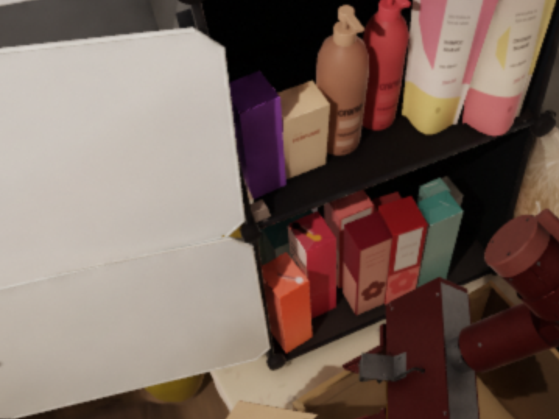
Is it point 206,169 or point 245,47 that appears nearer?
point 206,169

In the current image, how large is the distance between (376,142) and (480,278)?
1.278ft

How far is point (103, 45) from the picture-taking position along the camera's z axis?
1.961ft

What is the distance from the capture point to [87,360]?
0.953 m

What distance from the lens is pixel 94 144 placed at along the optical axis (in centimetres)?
67.3

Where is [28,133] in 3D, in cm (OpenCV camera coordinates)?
(-22.4, -6.8, 64.6)

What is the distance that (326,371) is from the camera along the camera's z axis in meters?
1.097

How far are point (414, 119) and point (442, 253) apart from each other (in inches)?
10.33

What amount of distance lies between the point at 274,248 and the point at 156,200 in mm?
319

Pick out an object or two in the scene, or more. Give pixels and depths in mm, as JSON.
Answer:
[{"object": "red box", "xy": [400, 271], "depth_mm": 1070}, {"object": "teal box", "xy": [442, 229], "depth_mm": 1024}]

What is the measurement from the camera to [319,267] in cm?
102.3

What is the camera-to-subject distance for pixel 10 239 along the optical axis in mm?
742

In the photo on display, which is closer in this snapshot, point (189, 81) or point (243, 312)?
point (189, 81)

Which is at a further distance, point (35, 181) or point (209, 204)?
point (209, 204)

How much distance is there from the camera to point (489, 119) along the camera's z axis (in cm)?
89.0

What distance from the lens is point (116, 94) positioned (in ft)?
2.086

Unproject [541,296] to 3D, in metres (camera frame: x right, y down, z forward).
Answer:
(0.209, 0.069, 0.539)

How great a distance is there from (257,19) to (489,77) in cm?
33.7
